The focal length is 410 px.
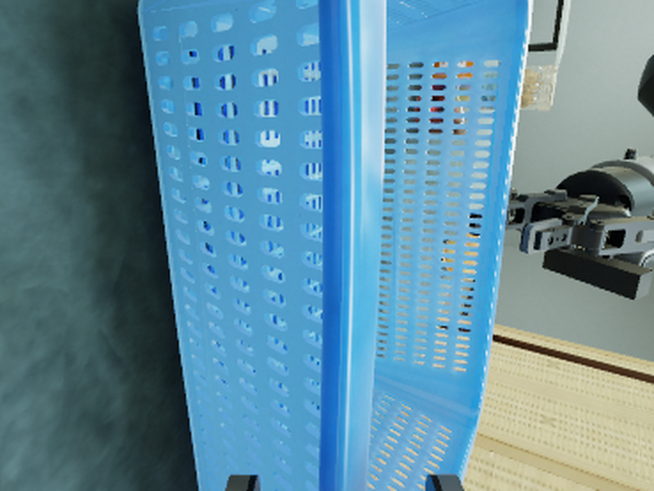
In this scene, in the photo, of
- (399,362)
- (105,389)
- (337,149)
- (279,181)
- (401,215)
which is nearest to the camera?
(337,149)

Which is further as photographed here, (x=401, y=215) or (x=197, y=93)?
(x=401, y=215)

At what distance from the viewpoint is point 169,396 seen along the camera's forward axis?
0.186 metres

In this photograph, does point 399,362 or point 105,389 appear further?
point 399,362

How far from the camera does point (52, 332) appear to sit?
13.5 cm

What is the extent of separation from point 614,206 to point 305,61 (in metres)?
0.364

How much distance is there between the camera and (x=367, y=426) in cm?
10.2

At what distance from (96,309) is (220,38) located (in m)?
0.104

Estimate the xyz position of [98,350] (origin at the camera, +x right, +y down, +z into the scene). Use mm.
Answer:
(-84, 38, 151)

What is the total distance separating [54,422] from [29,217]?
0.235ft

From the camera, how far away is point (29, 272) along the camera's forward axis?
0.126 meters

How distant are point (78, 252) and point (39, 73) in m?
0.057

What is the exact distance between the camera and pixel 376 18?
7.0 cm

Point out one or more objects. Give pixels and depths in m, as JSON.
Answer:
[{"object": "blue basket", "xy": [303, 321], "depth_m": 0.113}]

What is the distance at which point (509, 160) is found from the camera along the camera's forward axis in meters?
0.291

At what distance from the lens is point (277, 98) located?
0.323 feet

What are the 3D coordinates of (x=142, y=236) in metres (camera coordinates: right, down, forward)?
(-0.072, -0.004, 0.159)

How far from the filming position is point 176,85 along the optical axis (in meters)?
0.127
